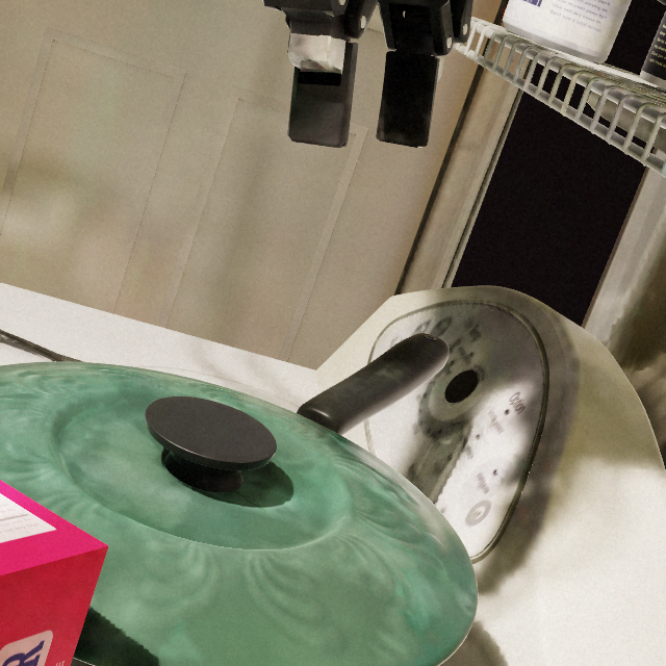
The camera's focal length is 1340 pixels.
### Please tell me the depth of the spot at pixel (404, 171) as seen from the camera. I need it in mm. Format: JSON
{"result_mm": 2141}

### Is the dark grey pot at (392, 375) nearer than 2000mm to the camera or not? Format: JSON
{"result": true}

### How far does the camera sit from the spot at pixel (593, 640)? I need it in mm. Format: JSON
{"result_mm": 619}

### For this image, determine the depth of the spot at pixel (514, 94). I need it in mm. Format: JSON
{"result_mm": 2132}

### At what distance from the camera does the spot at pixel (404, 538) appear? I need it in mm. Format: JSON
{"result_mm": 533}

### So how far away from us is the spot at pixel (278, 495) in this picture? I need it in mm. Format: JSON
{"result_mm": 538}

